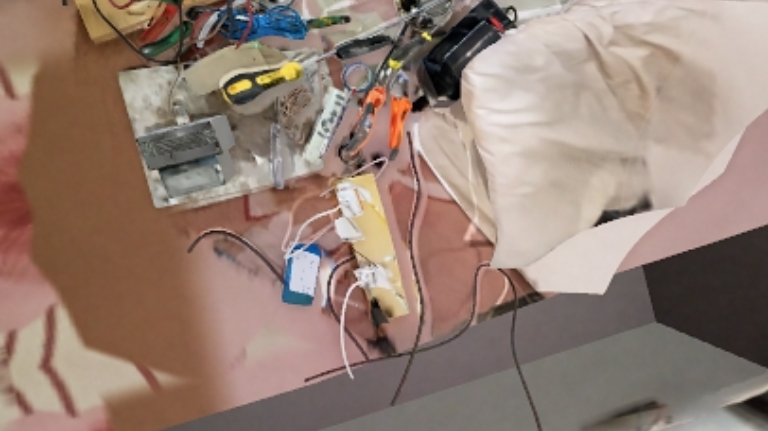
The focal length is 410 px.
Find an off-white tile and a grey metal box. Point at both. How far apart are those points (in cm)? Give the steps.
Off-white tile: at (152, 93), depth ≈ 65.0 cm
Grey metal box: at (188, 178), depth ≈ 58.4 cm
Offset in the image plane ≈ 16.5 cm
Depth offset = 65.0 - 58.4 = 6.6 cm
Total distance = √(offset in the image plane² + depth offset²) = √(16.5² + 6.6²) = 17.8 cm
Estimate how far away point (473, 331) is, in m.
1.311
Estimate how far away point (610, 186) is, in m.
0.633
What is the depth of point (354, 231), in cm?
63.1
